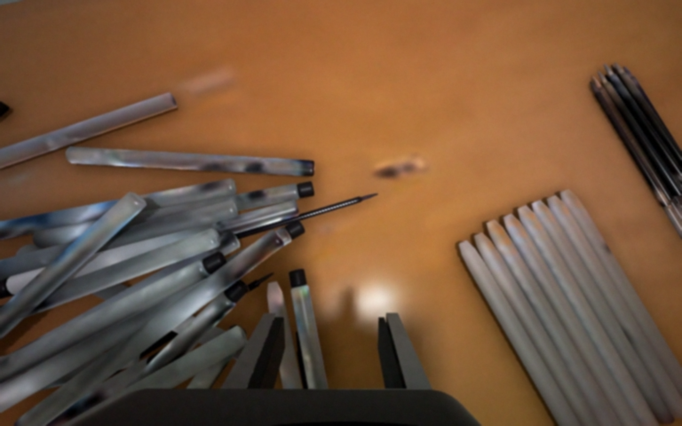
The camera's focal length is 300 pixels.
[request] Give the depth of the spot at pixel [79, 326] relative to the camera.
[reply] Approximately 0.126 m.
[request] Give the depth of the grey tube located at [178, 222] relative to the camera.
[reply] Approximately 0.149 m.
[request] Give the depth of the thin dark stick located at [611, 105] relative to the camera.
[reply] Approximately 0.194 m.
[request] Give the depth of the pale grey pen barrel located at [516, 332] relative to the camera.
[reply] Approximately 0.152 m.
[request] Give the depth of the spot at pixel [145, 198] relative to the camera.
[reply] Approximately 0.158 m.
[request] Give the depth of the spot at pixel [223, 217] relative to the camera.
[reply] Approximately 0.153 m.
